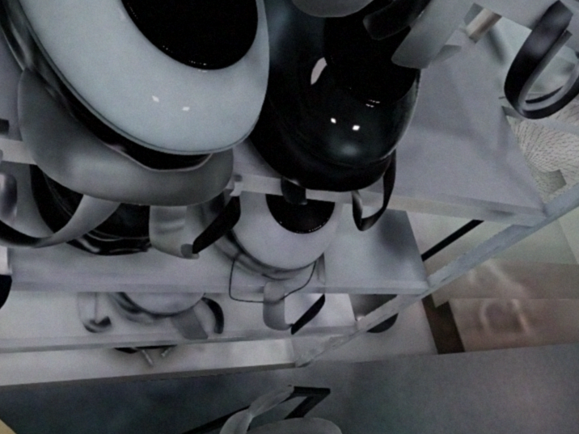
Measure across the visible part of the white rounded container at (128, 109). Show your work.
Physical size ≈ 29.8 cm
Edge pixels: (17, 103), (258, 118)
Size in pixels = √((258 - 17)² + (118 - 103)²) = 241 px
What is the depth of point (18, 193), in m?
1.088
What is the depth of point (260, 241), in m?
1.199
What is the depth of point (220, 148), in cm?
69.4
